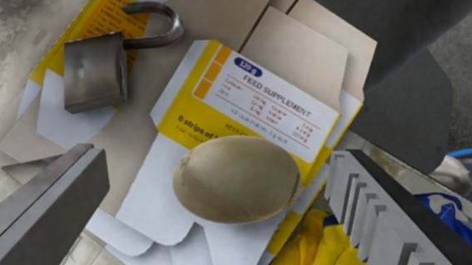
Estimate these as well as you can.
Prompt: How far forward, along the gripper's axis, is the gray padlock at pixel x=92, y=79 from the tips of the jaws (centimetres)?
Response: Something like 13.8 cm.

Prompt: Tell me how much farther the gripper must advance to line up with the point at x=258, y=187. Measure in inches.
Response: Approximately 3.3 in.

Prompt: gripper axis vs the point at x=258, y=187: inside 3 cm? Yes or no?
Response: no

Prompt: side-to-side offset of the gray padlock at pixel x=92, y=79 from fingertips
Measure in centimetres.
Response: 8.1 cm left to line up with the gray padlock at pixel x=92, y=79.

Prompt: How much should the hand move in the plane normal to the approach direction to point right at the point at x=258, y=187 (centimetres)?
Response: To line the gripper up with the point at x=258, y=187 in its own frame, it should move 1.9 cm right and 5.0 cm down.

